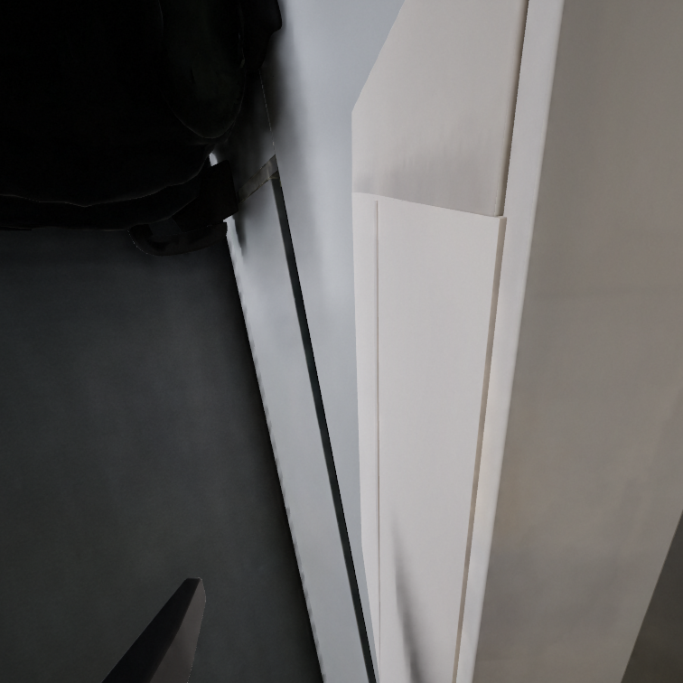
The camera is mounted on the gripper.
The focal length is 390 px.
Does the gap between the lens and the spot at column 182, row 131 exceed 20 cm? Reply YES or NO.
YES
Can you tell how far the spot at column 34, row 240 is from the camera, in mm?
about 378 mm
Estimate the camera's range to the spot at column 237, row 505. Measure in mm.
about 496 mm
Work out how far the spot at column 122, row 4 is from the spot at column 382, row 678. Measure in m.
about 0.394 m
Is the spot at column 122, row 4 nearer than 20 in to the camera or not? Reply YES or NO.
YES
